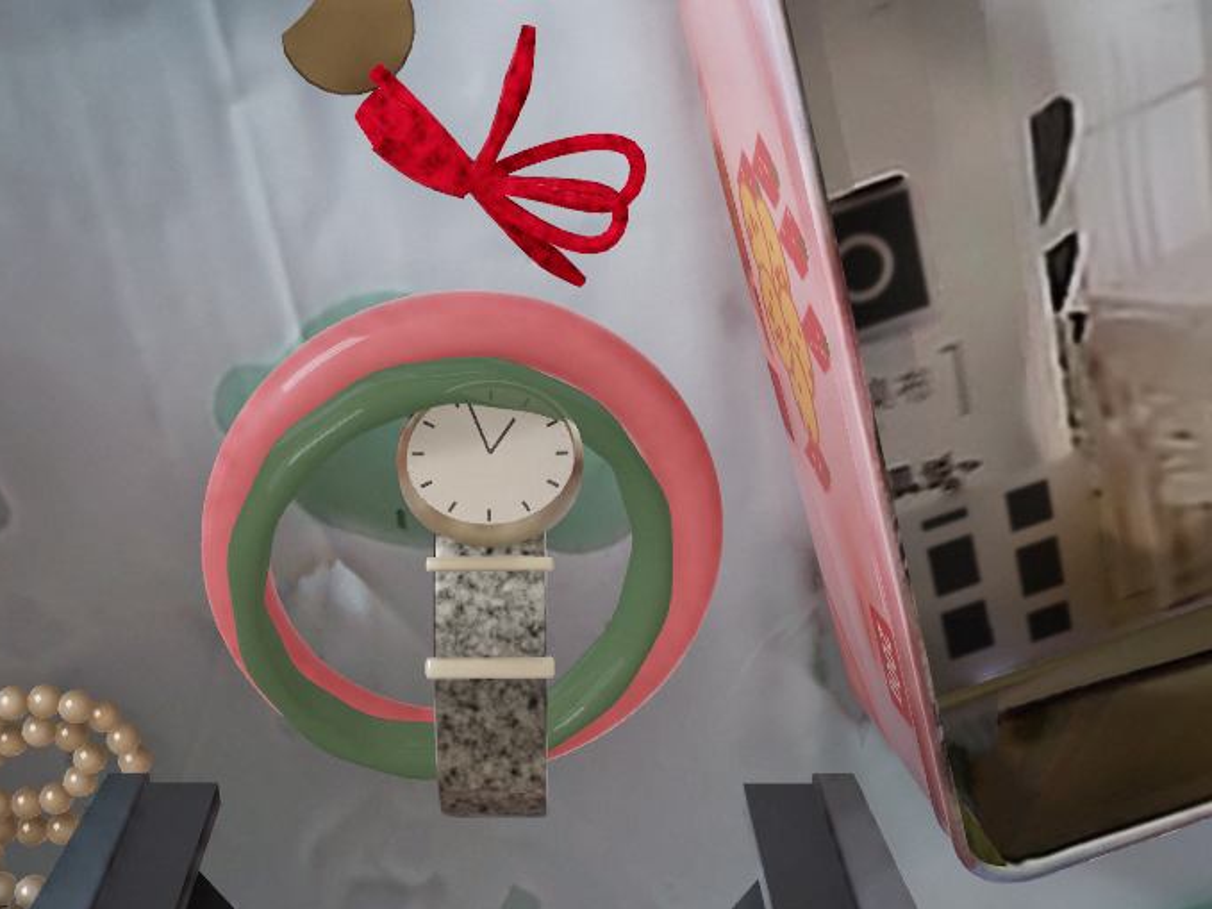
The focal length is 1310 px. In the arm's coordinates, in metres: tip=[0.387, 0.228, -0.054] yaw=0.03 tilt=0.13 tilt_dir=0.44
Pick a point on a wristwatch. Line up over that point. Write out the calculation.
Wristwatch: at (495, 486)
Where the gripper would land: (457, 658)
Gap right in the picture ≈ 0.007 m
Gap up in the picture ≈ 0.021 m
Picture right, in the arm's axes = (cos(yaw), sin(yaw)) = (cos(0.03), sin(0.03)) = (1.000, 0.030)
Picture up, in the arm's axes = (-sin(yaw), cos(yaw)) = (-0.030, 1.000)
Move = gap right × picture right + gap up × picture up = 0.007 × (1.000, 0.030) + 0.021 × (-0.030, 1.000) = (0.006, 0.021) m
Goal = tip + move = (0.387, 0.228) + (0.006, 0.021) = (0.393, 0.249) m
Distance to move = √(0.006² + 0.021²) = 0.022 m
Lined up to begin with (within 0.02 m)? 0.022 ≥ 0.02, so no
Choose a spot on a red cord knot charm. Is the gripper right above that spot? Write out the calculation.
Red cord knot charm: at (348, 31)
Where the gripper would land: (457, 658)
Gap right in the picture ≈ -0.011 m
Gap up in the picture ≈ 0.080 m
Picture right, in the arm's axes = (cos(yaw), sin(yaw)) = (cos(0.03), sin(0.03)) = (1.000, 0.030)
Picture up, in the arm's axes = (-sin(yaw), cos(yaw)) = (-0.030, 1.000)
Move = gap right × picture right + gap up × picture up = -0.011 × (1.000, 0.030) + 0.080 × (-0.030, 1.000) = (-0.013, 0.080) m
Goal = tip + move = (0.387, 0.228) + (-0.013, 0.080) = (0.374, 0.308) m
Distance to move = √((-0.013)² + 0.080²) = 0.081 m
Lined up (within 0.02 m)? 0.081 ≥ 0.02, so no
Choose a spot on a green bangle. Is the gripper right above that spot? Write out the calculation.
Green bangle: at (365, 395)
Where the gripper would land: (457, 658)
Gap right in the picture ≈ -0.011 m
Gap up in the picture ≈ 0.033 m
Picture right, in the arm's axes = (cos(yaw), sin(yaw)) = (cos(0.03), sin(0.03)) = (1.000, 0.030)
Picture up, in the arm's axes = (-sin(yaw), cos(yaw)) = (-0.030, 1.000)
Move = gap right × picture right + gap up × picture up = -0.011 × (1.000, 0.030) + 0.033 × (-0.030, 1.000) = (-0.012, 0.033) m
Goal = tip + move = (0.387, 0.228) + (-0.012, 0.033) = (0.375, 0.261) m
Distance to move = √((-0.012)² + 0.033²) = 0.035 m
Lined up (within 0.02 m)? 0.035 ≥ 0.02, so no
